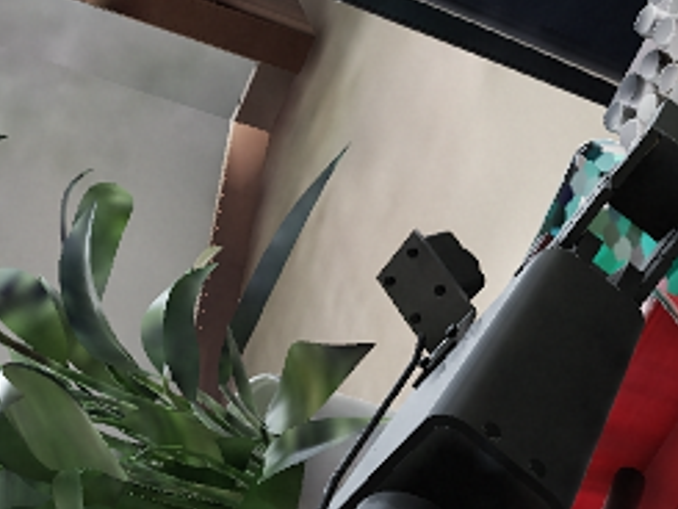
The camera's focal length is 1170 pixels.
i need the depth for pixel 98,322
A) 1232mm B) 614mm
B)
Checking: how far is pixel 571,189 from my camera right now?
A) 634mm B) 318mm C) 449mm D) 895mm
A)
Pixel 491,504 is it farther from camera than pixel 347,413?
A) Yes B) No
B)
